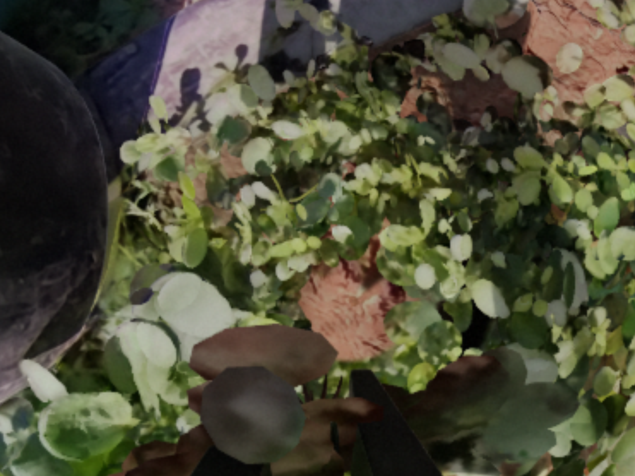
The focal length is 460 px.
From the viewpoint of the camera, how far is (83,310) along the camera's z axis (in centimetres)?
27.4

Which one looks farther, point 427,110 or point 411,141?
point 427,110

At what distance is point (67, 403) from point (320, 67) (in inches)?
10.13

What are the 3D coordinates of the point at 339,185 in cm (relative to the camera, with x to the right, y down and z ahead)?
(1.1, -2.7, 23.6)

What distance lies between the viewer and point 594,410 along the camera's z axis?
7.60 inches

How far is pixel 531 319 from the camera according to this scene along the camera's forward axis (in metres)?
0.189

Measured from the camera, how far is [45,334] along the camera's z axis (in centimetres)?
23.6

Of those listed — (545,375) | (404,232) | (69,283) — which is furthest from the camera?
(69,283)

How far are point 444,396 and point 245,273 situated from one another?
16.3 centimetres

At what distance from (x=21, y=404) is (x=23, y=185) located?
0.160m

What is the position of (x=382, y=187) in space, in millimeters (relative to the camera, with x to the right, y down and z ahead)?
(35, -28, 247)

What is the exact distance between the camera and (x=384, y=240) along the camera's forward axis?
0.230 m

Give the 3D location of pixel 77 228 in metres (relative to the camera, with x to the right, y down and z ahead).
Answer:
(-0.143, -0.008, 0.248)

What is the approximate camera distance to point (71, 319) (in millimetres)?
262

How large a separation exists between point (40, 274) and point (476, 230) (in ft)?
0.766

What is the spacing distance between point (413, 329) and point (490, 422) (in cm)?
19.9

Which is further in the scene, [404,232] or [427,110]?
[427,110]

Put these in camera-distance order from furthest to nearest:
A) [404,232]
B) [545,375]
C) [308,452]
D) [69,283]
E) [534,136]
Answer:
[534,136], [69,283], [404,232], [545,375], [308,452]

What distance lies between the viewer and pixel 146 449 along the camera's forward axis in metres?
0.074

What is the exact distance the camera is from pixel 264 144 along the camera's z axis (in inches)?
9.92

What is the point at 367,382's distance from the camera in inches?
3.14

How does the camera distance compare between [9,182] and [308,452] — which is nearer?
[308,452]

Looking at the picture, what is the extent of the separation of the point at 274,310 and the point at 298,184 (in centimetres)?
8.5
